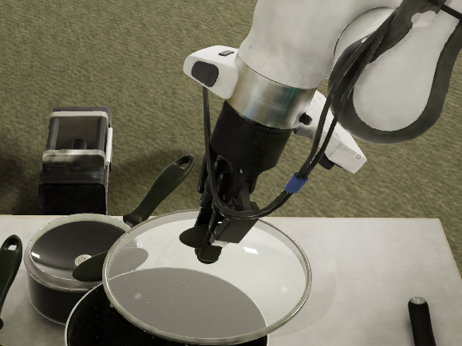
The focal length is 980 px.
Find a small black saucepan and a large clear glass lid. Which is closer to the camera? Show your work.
Small black saucepan: at (167, 183), depth ≈ 134.3 cm
Large clear glass lid: at (189, 286), depth ≈ 105.3 cm
Compare the depths: 105.3 < 134.3
Answer: large clear glass lid
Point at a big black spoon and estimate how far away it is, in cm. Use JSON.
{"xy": [415, 308], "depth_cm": 124.9}
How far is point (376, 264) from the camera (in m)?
1.351
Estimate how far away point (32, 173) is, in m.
2.359
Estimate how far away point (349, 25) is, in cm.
91.6
